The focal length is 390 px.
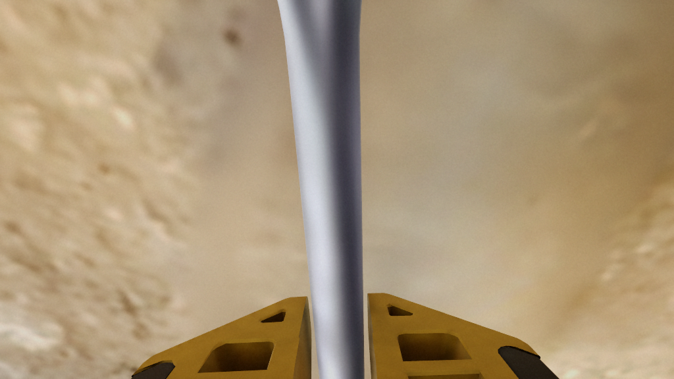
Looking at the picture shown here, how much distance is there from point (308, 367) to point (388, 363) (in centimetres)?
3.1

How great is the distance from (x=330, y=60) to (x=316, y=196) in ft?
0.07

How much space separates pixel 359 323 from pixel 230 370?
0.090 ft

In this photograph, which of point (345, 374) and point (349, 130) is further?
point (345, 374)

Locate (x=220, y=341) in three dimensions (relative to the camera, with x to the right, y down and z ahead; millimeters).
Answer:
(-21, 27, 70)

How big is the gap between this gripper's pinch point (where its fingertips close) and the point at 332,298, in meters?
0.02

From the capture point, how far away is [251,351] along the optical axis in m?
0.07

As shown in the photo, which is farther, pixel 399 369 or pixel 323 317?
pixel 323 317

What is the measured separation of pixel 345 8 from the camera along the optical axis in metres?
0.05

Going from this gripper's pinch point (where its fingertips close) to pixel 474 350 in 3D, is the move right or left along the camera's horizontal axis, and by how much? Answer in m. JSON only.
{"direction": "right", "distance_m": 0.022}

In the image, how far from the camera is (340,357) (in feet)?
0.28

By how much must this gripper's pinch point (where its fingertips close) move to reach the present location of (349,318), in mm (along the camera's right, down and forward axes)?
(2, -2, -13)

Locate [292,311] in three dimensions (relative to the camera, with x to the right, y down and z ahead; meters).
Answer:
(-0.009, 0.025, 0.081)

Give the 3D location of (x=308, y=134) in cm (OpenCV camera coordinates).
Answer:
(-0.5, -0.9, 6.2)

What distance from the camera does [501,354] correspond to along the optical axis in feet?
0.20

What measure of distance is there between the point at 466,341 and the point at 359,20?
0.05m

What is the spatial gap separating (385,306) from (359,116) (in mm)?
41

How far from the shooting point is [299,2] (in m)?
0.05

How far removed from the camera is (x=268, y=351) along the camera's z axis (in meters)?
0.07

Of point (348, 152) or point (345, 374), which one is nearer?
point (348, 152)

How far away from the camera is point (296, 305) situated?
0.274 ft

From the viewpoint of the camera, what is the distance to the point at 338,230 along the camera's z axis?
0.07m

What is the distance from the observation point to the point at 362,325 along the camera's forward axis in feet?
0.29
